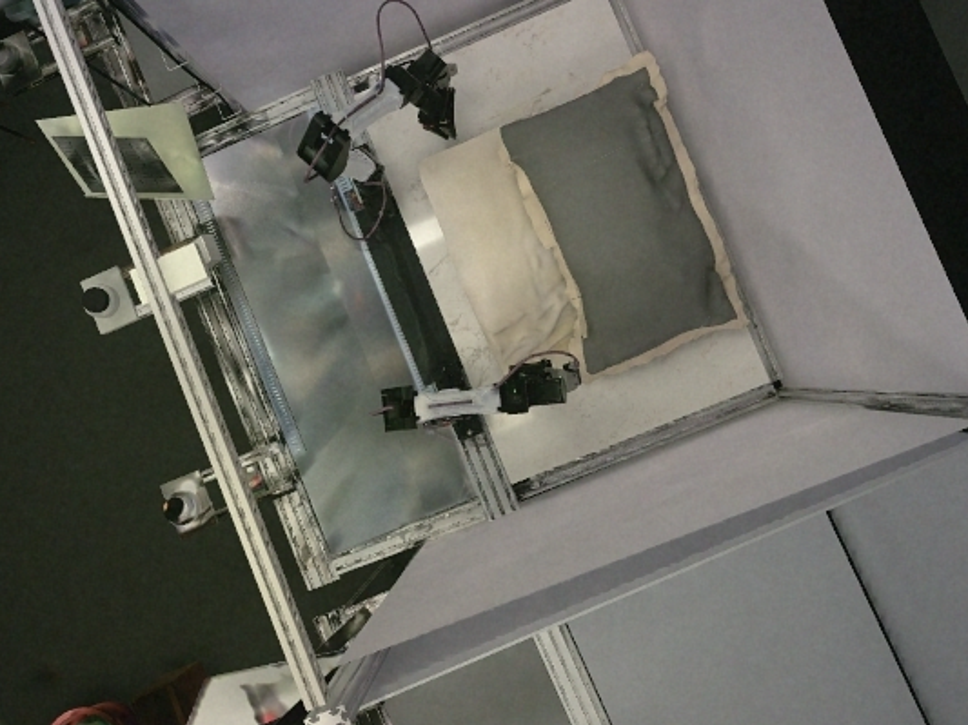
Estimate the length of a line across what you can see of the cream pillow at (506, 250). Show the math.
Actual span ≈ 21.9 cm
Edge pixels: (456, 272), (537, 237)
Apparent span = √((537 − 456)² + (272 − 237)²) = 88 px
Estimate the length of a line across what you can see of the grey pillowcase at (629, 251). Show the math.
Actual span ≈ 65.1 cm
Edge pixels: (574, 98), (666, 352)
Apparent span = √((666 − 574)² + (352 − 98)²) = 270 px
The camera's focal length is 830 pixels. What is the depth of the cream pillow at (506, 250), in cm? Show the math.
Depth = focal length × actual span ÷ apparent span = 830 × 21.9 ÷ 88 = 206.6 cm
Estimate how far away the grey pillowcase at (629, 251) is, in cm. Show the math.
Depth = focal length × actual span ÷ apparent span = 830 × 65.1 ÷ 270 = 200.1 cm
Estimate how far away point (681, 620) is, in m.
2.071
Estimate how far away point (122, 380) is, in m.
3.015
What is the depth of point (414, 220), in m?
2.161
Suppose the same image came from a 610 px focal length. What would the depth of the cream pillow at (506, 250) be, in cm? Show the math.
Depth = focal length × actual span ÷ apparent span = 610 × 21.9 ÷ 88 = 151.8 cm
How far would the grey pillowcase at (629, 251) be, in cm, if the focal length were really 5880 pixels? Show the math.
Depth = focal length × actual span ÷ apparent span = 5880 × 65.1 ÷ 270 = 1417.7 cm
